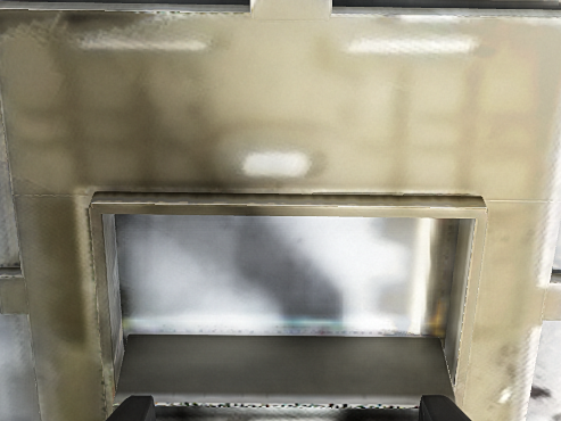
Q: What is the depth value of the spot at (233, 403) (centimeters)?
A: 12.1
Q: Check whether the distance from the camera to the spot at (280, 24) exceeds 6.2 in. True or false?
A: False
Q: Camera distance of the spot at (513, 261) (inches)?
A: 4.8
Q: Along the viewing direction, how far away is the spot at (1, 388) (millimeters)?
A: 134
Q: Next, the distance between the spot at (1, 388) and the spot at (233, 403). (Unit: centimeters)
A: 3.5
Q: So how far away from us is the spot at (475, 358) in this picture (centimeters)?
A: 12.9
